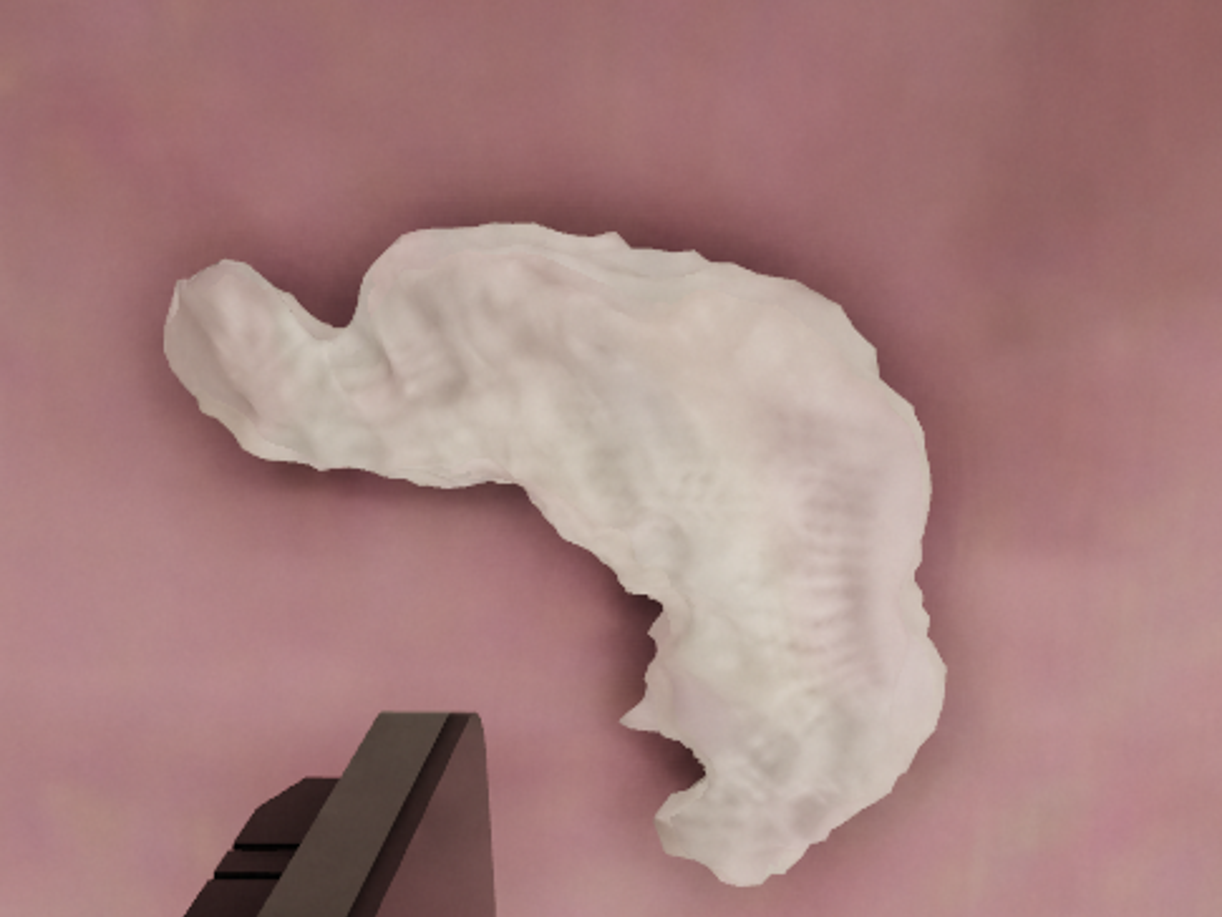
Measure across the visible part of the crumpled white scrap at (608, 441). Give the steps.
Physical span ≈ 6.1 cm
Edge pixels: (395, 239), (924, 742)
Span in the image = √((924 - 395)² + (742 - 239)²) = 730 px
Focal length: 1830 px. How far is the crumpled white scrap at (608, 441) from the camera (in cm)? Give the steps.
Depth = focal length · physical span / span in the image = 1830 · 6.1 / 730 = 15.3 cm
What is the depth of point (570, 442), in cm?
14.9
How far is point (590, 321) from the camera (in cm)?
14.6
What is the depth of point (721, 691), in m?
0.156
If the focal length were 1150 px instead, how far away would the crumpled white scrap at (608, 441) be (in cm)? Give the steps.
Depth = focal length · physical span / span in the image = 1150 · 6.1 / 730 = 9.6 cm
